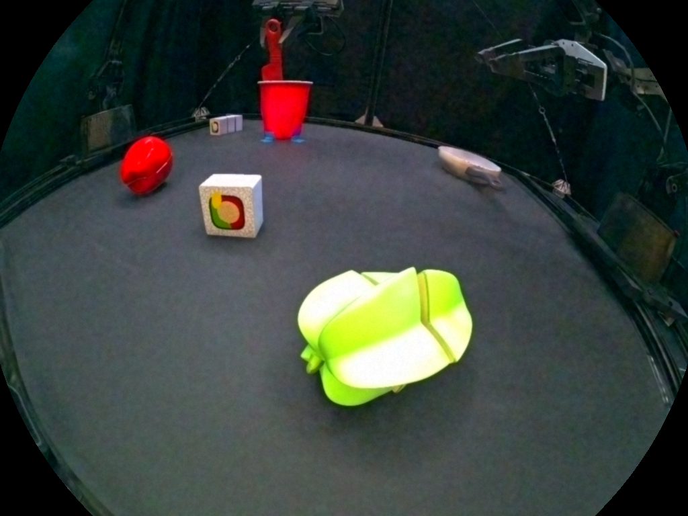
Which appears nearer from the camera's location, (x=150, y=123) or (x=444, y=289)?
(x=444, y=289)

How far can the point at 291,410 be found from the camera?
0.250ft

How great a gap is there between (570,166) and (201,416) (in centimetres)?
85.2

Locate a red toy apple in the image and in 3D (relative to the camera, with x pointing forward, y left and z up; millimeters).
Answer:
(156, 152), at (178, 183, 102)

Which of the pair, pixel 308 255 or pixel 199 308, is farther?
pixel 308 255

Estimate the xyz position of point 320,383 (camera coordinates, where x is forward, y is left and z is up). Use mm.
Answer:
(87, 9, -48)

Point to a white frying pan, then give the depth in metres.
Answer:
[491, 171], 0.328 metres

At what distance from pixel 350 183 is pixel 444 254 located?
0.133m

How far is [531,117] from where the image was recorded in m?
0.451

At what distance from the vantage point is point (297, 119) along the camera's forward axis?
0.388 metres

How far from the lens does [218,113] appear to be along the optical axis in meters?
0.680

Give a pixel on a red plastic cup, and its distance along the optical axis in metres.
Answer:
(283, 105), 0.351 metres

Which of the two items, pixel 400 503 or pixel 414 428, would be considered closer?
pixel 400 503

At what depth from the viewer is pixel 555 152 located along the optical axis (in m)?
0.473

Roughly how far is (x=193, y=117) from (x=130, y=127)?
0.404 meters

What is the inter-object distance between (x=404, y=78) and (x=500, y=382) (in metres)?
0.667

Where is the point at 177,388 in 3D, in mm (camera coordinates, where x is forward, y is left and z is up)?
(72, 65, -51)

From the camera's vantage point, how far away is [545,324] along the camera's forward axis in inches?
4.82

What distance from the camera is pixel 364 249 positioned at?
0.531 feet

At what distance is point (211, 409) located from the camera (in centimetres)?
7.0
